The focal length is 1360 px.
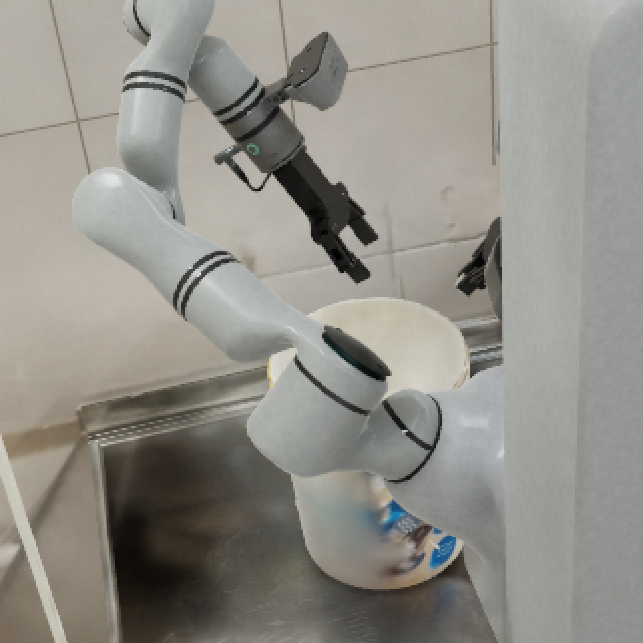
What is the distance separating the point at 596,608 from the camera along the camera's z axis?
0.966 meters

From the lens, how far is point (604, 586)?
95.4 cm

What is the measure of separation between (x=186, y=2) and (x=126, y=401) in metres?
0.714

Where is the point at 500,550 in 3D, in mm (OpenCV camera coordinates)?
(156, 199, 1184)

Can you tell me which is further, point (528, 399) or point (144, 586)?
point (144, 586)

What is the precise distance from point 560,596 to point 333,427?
23.4 centimetres

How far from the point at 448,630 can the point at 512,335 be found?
655 mm

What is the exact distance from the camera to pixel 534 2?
77.3 centimetres

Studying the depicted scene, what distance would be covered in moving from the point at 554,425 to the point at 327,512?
2.126 feet

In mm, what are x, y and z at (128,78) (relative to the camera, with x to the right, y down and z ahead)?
(-179, -225, 1263)

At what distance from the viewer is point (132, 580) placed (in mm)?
1637

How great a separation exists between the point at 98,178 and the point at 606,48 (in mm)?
608

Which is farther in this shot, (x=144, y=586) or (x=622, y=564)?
(x=144, y=586)

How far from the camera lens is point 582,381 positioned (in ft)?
2.747

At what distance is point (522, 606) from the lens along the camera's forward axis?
111.7 centimetres

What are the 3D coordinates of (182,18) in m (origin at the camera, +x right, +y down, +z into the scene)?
(-0.127, -0.277, 1.248)

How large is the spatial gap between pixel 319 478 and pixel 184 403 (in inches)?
15.84

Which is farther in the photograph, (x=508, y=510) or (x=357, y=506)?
(x=357, y=506)

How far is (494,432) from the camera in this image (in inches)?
45.95

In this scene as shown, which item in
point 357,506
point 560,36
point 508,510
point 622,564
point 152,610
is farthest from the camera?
point 152,610

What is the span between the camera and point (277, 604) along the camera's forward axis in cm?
158.5

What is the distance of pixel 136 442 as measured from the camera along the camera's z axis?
6.009 ft

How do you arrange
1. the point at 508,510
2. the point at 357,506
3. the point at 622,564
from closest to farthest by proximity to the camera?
the point at 622,564 < the point at 508,510 < the point at 357,506
